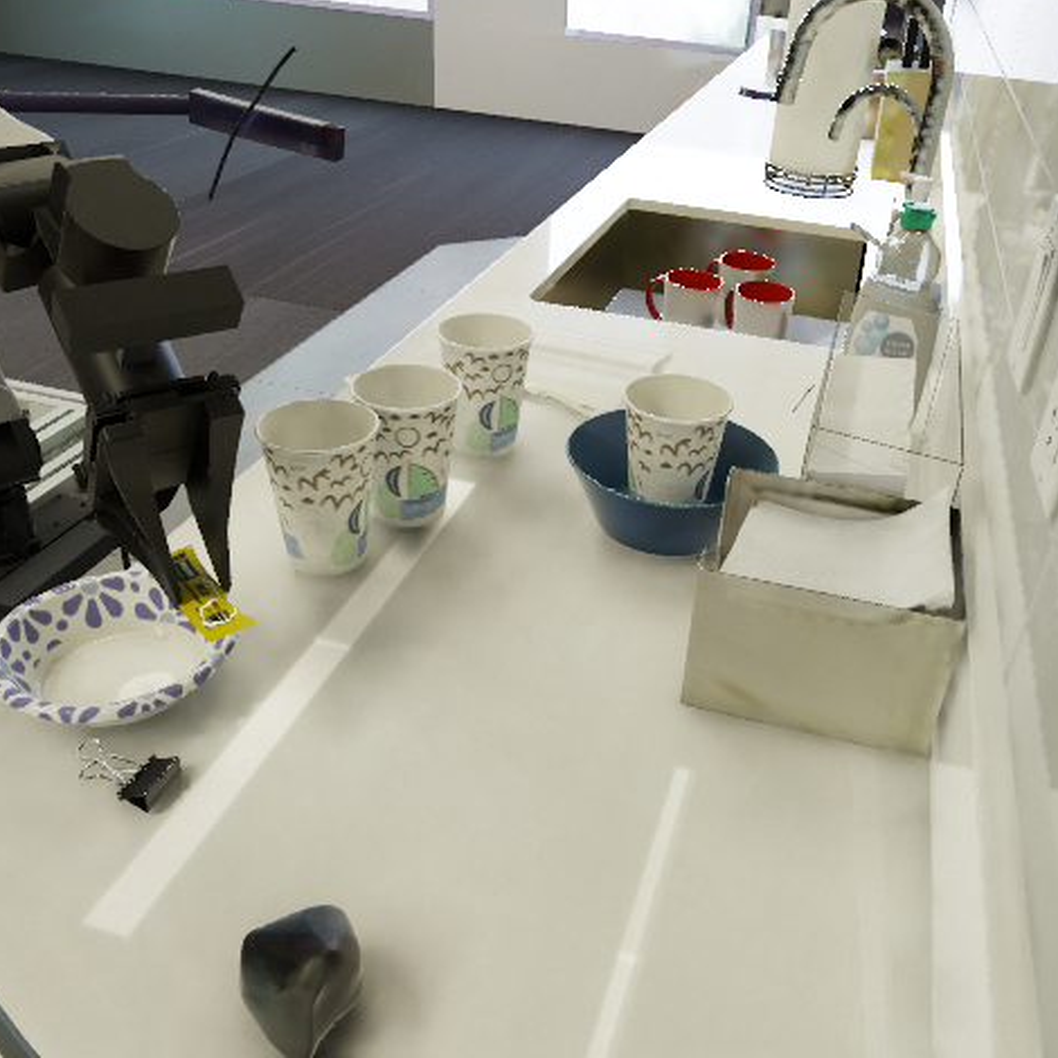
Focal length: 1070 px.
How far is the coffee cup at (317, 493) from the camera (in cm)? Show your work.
Physical span ≈ 13.4 cm
Edges: (317, 399), (317, 575)
Span in pixels = 575 - 399 = 176 px
Distance = focal length * physical span / span in pixels = 1070 * 13.4 / 176 = 81.5 cm
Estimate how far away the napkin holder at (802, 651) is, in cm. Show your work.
Physical span ≈ 16.0 cm
Edges: (695, 579), (960, 638)
Span in pixels = sqrt((960 - 695)^2 + (638 - 579)^2) = 271 px
Distance = focal length * physical span / span in pixels = 1070 * 16.0 / 271 = 63.2 cm
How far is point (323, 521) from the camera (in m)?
0.779
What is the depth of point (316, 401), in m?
0.812
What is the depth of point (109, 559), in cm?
229.3
